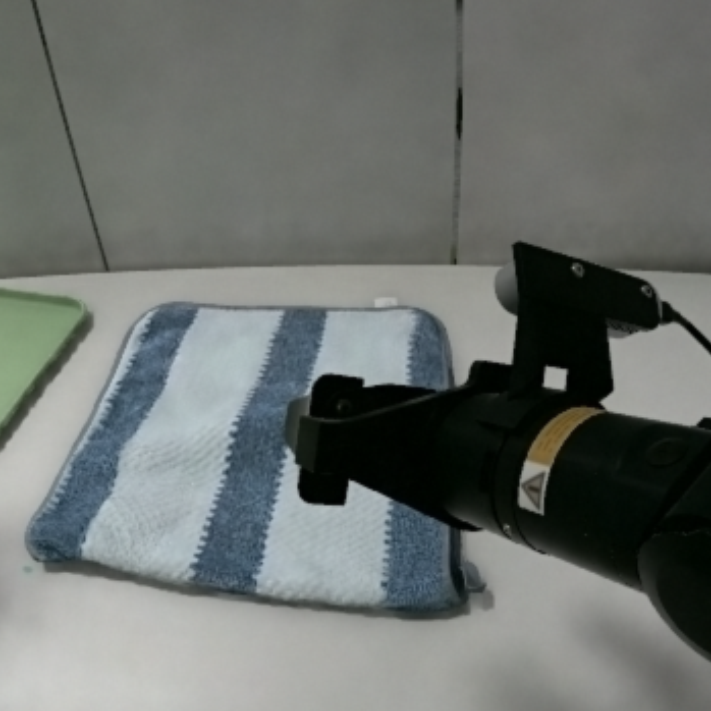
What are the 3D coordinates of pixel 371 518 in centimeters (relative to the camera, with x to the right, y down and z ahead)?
(1.3, 12.3, 55.8)

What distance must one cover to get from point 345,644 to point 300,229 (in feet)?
1.520

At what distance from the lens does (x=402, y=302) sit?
0.775m

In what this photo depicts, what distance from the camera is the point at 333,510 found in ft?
1.854

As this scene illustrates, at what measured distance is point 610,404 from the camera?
0.661 metres

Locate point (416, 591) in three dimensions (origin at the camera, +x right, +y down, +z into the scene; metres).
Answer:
(0.045, 0.164, 0.505)

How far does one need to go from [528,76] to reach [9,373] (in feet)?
1.967

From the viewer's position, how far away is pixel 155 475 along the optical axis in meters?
0.588

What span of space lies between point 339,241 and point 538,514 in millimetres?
599

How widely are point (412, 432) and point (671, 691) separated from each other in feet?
1.053

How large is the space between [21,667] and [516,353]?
1.412ft

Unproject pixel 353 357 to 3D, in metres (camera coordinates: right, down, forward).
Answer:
(-0.002, 0.002, 0.697)

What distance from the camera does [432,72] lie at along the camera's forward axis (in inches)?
26.70

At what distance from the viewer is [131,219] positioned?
80.2cm

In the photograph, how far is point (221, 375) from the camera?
68.5 cm

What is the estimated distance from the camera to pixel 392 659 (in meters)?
0.488

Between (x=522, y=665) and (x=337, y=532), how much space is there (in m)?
0.170

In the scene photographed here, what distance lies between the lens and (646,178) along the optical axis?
0.758 meters
